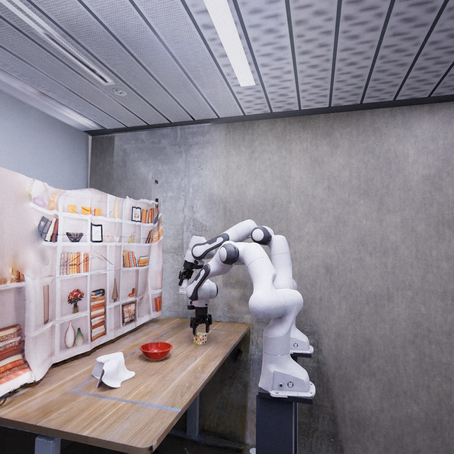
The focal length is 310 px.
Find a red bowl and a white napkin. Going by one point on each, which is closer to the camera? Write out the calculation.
Red bowl: pixel (148, 353), depth: about 153.4 cm
White napkin: pixel (111, 367), depth: about 127.1 cm
Compare the depths: 127.1 < 153.4
Closer to the camera: white napkin
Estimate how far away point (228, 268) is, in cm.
161.6
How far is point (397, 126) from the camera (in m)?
2.132
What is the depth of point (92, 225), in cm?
166.4
